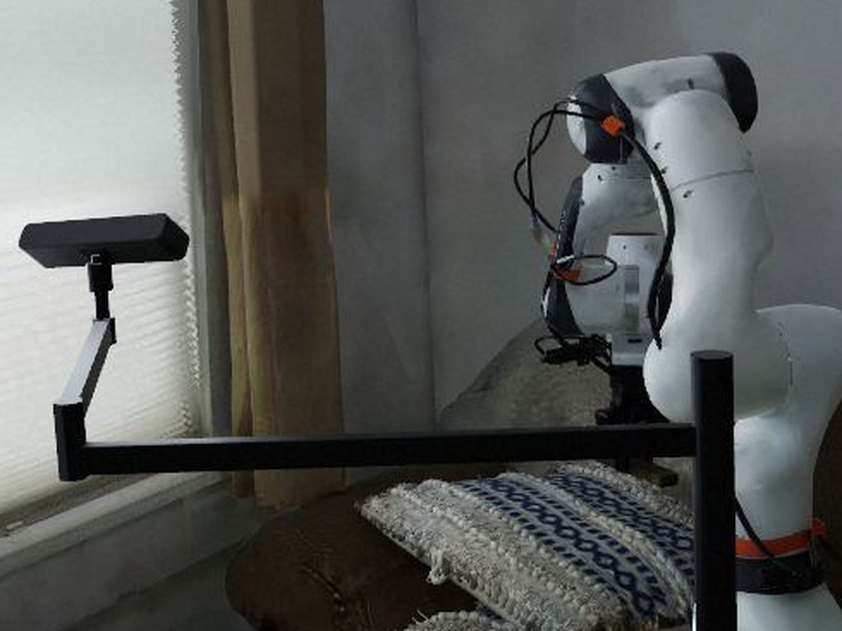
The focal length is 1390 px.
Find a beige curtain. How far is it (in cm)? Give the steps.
Position in the image: (282, 279)
Edge pixels: (211, 99), (326, 92)
Size in pixels = √((326 - 211)² + (99 - 92)²) = 115 px
Actual size ≈ 18.3 cm
Depth = focal length × actual size / size in pixels = 1390 × 18.3 / 115 = 221.2 cm
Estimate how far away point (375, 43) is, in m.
2.864
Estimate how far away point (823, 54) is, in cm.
254.2
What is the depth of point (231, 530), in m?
2.376
